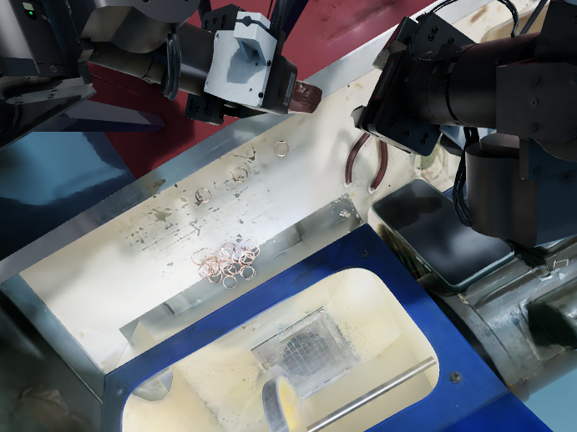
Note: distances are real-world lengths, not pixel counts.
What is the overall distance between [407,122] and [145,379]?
0.352 meters

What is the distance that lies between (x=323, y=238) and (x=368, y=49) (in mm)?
258

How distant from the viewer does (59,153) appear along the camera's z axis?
886 millimetres

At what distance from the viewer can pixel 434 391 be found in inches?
10.13

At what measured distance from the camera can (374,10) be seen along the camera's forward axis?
1.318 meters

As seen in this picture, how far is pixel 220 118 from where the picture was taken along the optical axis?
32.5 cm

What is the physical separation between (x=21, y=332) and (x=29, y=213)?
252mm

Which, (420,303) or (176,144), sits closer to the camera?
(420,303)

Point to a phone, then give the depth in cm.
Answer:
[427, 238], 43.7 cm

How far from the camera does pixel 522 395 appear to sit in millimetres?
367

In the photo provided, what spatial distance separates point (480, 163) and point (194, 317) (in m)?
0.422

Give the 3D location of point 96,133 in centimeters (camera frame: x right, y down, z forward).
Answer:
(-65.6, -28.1, 119.7)

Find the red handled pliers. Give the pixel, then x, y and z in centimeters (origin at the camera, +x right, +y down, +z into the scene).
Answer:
(356, 146), at (9.2, -9.4, 48.6)

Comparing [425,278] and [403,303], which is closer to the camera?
[403,303]

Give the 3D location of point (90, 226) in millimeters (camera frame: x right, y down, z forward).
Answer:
(-263, 14, 465)

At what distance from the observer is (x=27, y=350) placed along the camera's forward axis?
0.493 metres

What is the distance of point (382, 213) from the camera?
494 mm

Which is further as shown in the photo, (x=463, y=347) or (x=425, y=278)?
(x=425, y=278)

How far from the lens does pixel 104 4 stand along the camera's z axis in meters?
0.192
